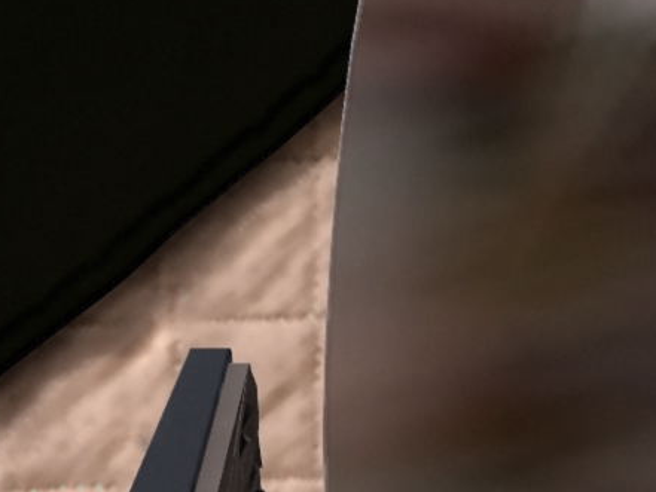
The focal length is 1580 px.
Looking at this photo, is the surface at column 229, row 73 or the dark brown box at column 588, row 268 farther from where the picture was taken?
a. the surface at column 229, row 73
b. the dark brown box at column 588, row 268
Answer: a
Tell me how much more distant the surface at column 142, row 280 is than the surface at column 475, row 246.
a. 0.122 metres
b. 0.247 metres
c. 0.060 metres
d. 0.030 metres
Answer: a
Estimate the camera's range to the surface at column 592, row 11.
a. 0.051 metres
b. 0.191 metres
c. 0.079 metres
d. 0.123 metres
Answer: b
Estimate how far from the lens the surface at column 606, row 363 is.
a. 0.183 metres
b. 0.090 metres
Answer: a
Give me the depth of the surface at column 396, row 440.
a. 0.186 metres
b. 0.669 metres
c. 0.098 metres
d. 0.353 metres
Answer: a
